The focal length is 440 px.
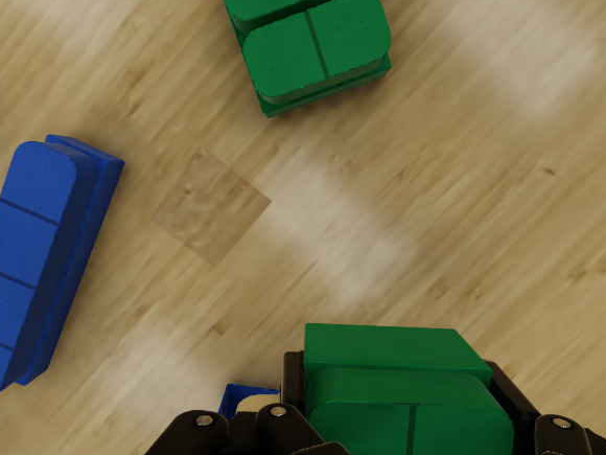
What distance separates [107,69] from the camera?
0.222 m

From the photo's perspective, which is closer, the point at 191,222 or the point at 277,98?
the point at 277,98

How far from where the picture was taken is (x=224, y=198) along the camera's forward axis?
229 millimetres

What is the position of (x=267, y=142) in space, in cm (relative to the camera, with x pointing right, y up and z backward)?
(-1.8, 4.3, -22.5)

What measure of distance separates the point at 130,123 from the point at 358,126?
0.117 meters

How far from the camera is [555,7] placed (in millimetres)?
213

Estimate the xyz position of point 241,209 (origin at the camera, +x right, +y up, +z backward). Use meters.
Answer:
(-0.032, 0.009, -0.230)

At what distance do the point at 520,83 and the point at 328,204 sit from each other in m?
0.113

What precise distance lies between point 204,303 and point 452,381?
0.469ft

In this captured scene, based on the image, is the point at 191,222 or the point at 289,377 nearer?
the point at 289,377

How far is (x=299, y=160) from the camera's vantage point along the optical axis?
8.89 inches

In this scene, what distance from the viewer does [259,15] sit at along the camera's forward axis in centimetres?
17.9

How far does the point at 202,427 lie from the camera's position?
0.345 feet

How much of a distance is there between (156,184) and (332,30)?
0.117 meters

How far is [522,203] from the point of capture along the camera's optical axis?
0.226 meters

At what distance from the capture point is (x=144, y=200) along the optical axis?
9.07 inches

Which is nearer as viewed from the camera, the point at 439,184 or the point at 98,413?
the point at 439,184

